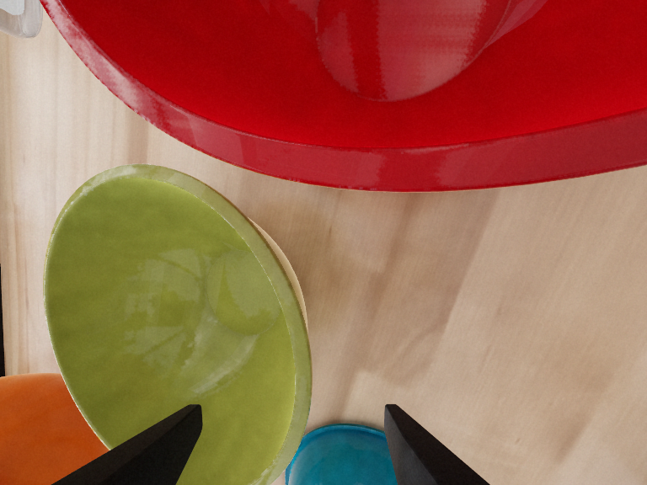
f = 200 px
- required lateral move for point <125, 306>: left
- point <239, 37> z distance from camera (cm): 11.6
- sideways and up-down TCP shift to point <239, 37> (cm; use signs: + is right and up): -3.8, +17.3
- point <281, 465> side-to-side offset from the gripper axis (cm; positive means right): -0.8
